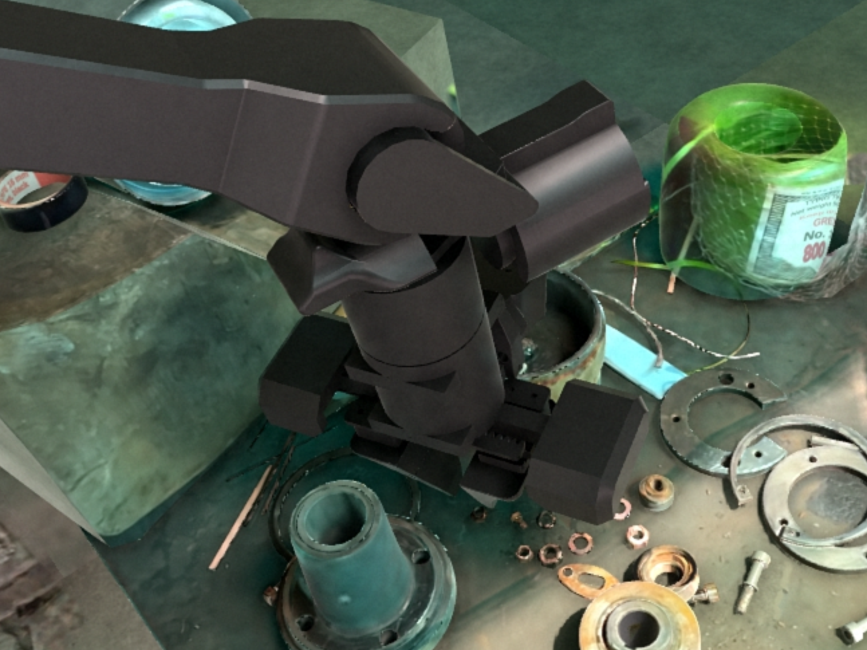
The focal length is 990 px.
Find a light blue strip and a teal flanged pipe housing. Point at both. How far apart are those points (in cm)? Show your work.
Light blue strip: at (622, 362), depth ≈ 63.3 cm
Teal flanged pipe housing: at (350, 594), depth ≈ 47.4 cm
Difference across the image ≈ 18.0 cm
Depth difference = 63.3 - 47.4 = 15.9 cm
Straight-line distance = sqrt(difference across the image^2 + depth difference^2) = sqrt(18.0^2 + 15.9^2) = 24.0 cm
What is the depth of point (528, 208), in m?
0.363
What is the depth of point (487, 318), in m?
0.428
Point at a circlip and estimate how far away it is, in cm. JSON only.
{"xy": [831, 425], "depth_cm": 58.2}
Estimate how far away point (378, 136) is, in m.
0.318
